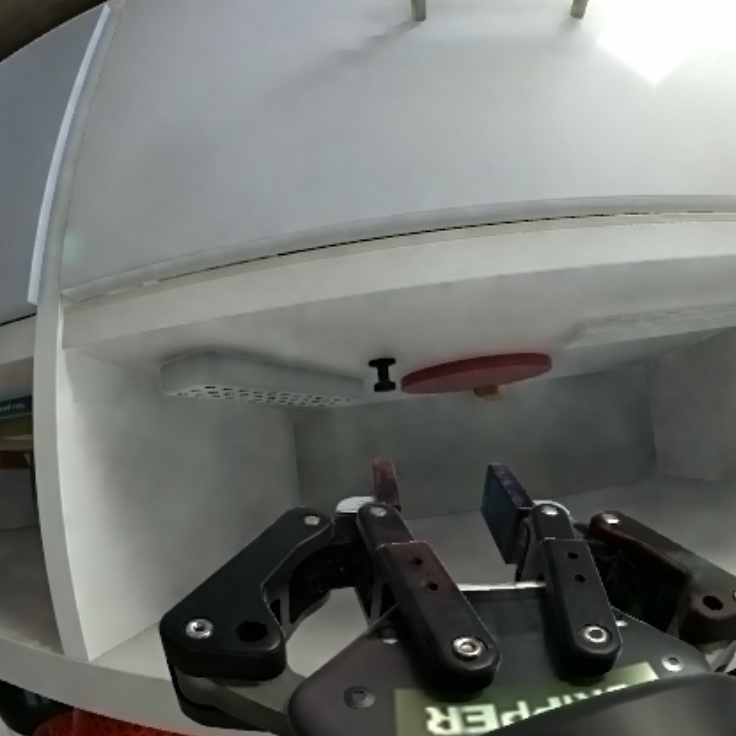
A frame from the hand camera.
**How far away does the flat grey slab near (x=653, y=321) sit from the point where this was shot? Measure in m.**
0.271

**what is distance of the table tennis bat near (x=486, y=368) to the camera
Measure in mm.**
357

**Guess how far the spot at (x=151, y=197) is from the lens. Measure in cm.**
19.9

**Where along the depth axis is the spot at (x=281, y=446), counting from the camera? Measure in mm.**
562

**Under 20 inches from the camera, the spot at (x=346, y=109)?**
Yes.

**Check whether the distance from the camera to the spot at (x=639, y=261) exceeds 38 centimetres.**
No.

